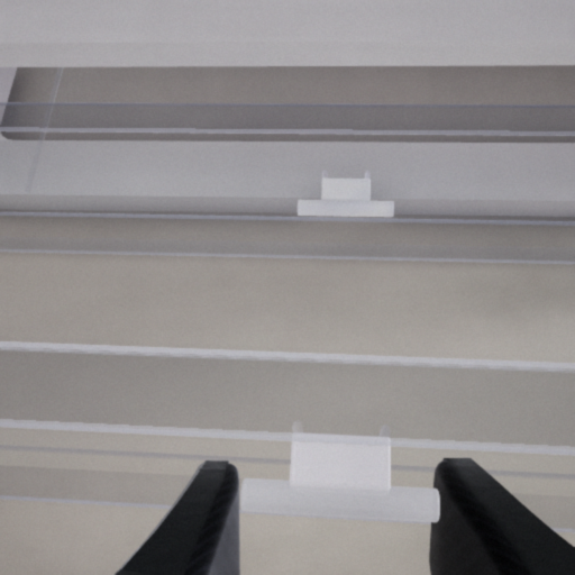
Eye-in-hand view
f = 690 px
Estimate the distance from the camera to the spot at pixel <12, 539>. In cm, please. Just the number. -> 20.6
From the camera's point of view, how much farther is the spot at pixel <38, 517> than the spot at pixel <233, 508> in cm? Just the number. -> 11.5
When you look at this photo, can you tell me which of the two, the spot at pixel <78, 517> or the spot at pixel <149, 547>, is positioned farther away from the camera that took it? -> spot at pixel <78, 517>
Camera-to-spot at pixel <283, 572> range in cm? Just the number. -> 19.8
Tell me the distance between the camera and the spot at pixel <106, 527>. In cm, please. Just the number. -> 20.6
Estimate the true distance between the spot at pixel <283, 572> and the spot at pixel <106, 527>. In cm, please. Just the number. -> 5.5
